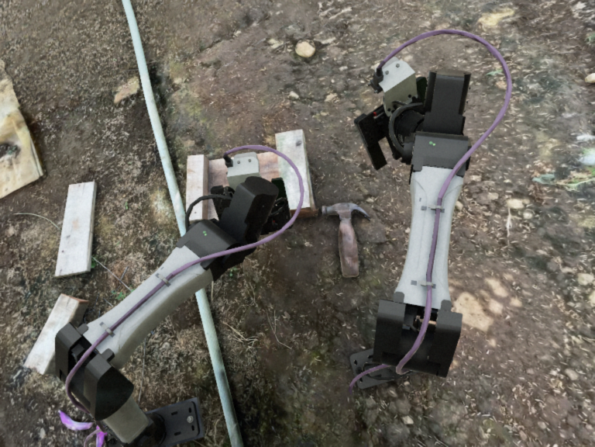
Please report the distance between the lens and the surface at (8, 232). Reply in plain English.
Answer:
Relative to the camera, the surface at (8, 232) sits at a depth of 123.5 cm.
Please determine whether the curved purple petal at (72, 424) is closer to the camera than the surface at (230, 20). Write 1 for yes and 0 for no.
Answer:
1
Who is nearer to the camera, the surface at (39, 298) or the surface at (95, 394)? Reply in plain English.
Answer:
Of the surface at (95, 394) and the surface at (39, 298), the one nearer the lens is the surface at (95, 394).
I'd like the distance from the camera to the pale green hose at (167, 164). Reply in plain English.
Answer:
The distance from the camera to the pale green hose at (167, 164) is 116.5 cm.
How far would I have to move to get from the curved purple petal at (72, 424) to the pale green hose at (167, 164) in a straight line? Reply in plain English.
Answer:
From the curved purple petal at (72, 424) to the pale green hose at (167, 164) it is 65.8 cm.
